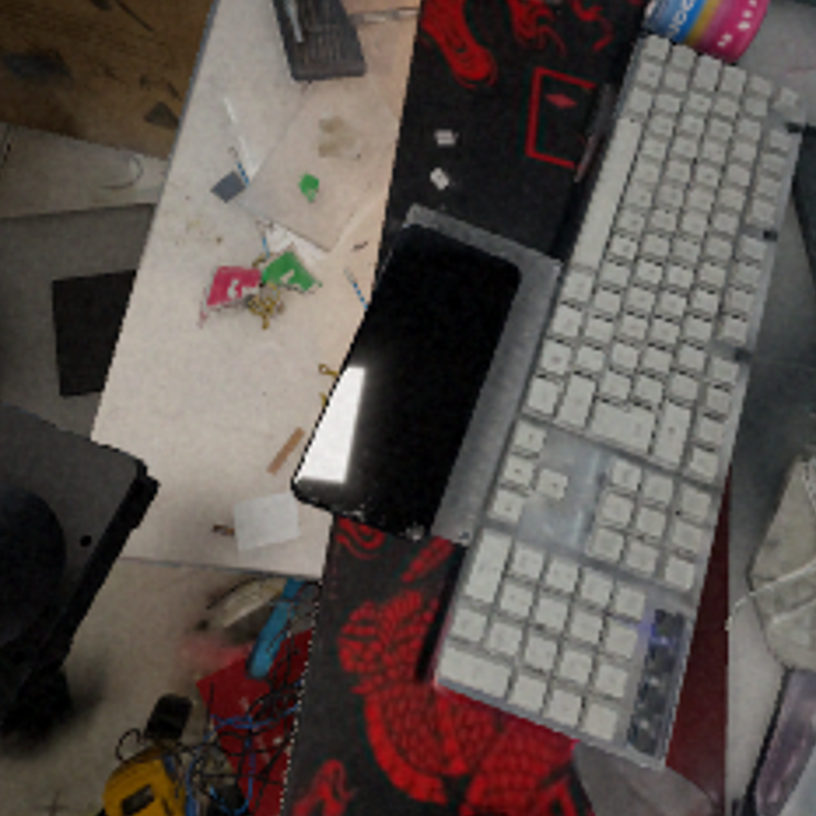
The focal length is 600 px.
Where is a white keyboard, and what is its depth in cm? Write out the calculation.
Location: (716, 145)
Opposite edges: (547, 727), (721, 61)
Span in the image = sqrt((721 - 547)^2 + (727 - 61)^2) = 688 px
Real span: about 42.3 cm
Distance = focal length * real span / span in the image = 600 * 42.3 / 688 = 36.9 cm
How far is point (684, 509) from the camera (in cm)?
33.7
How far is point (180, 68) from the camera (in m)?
1.024
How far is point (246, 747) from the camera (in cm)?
94.9
